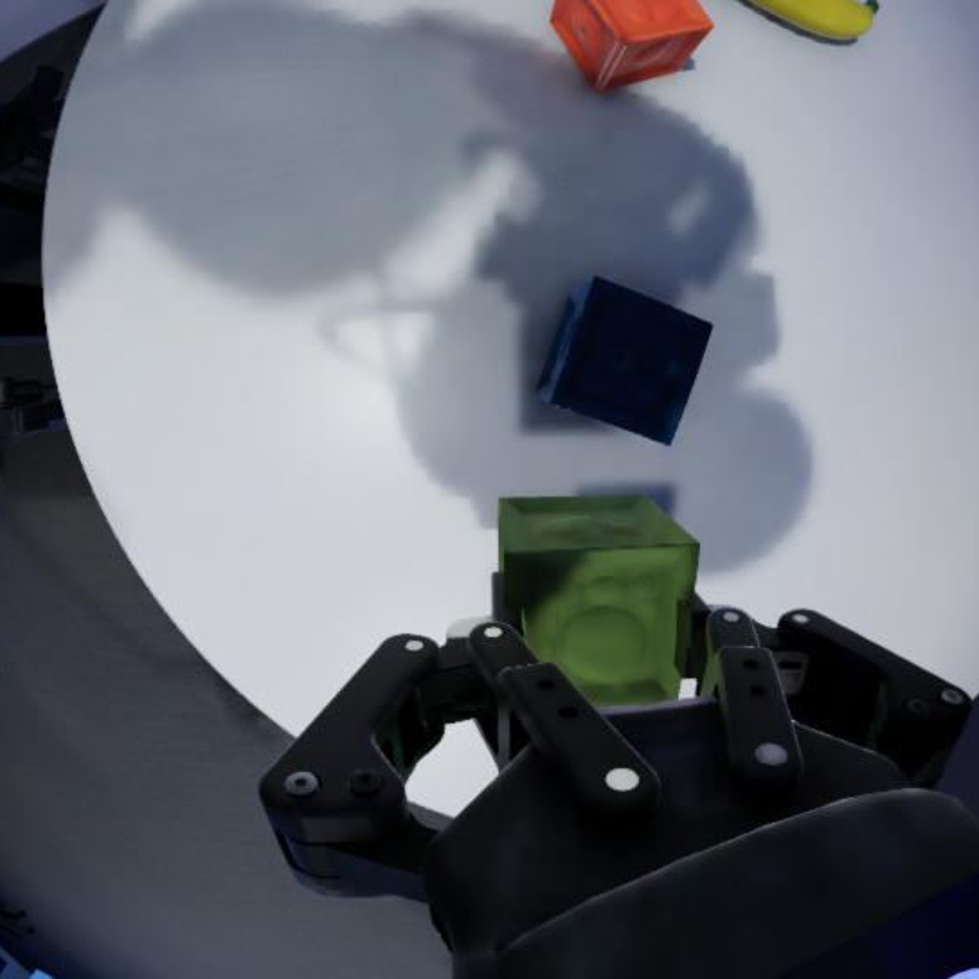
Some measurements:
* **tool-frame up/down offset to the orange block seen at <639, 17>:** 24 cm up.
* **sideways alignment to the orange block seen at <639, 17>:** 4 cm to the right.
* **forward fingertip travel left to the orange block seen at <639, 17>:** 5 cm.
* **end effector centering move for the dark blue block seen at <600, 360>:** 1 cm to the right, then 7 cm up.
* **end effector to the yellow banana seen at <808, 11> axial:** 8 cm.
